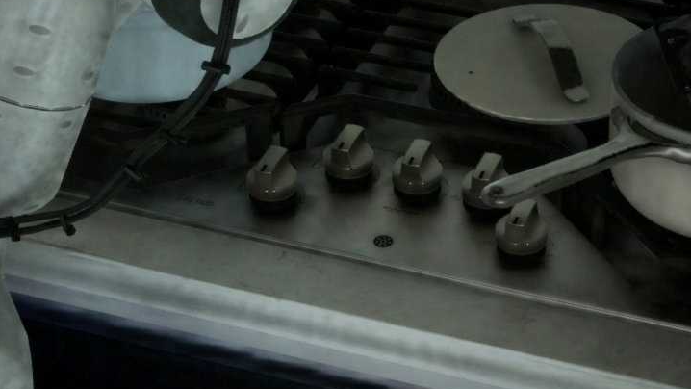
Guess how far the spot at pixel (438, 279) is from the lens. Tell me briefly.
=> 7.3 feet.
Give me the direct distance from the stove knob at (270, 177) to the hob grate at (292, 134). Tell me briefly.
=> ~0.3 feet
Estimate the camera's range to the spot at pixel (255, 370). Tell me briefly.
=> About 7.5 feet from the camera.
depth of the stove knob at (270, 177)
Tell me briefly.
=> Looks like 7.5 feet.
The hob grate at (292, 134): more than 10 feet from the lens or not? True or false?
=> False.
